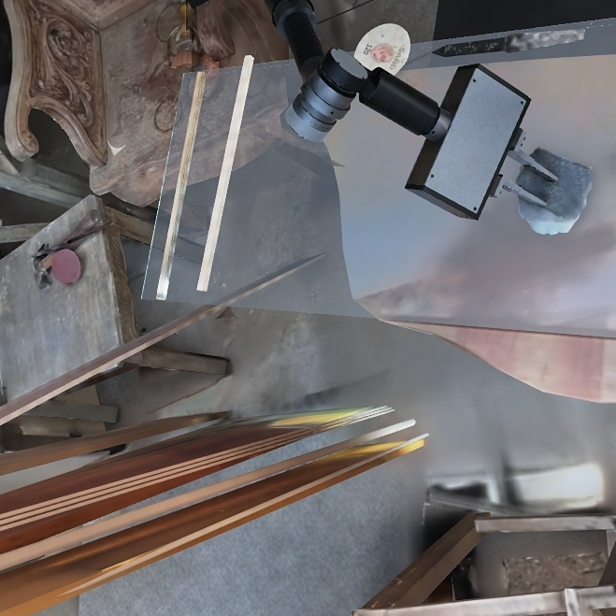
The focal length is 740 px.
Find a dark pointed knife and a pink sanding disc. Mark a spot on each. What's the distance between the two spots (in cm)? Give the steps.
Dark pointed knife: at (524, 38), depth ~ 97.5 cm
Pink sanding disc: at (67, 273), depth ~ 186.1 cm
Gap across the image ~ 97.5 cm
Depth gap = 186.1 - 97.5 = 88.6 cm
Total distance = sqrt(gap across the image**2 + depth gap**2) = sqrt(97.5**2 + 88.6**2) = 131.7 cm
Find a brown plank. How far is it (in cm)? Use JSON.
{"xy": [99, 364], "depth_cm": 132.5}
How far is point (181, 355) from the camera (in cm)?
199.3
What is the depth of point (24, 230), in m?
2.124
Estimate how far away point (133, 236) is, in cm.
203.1
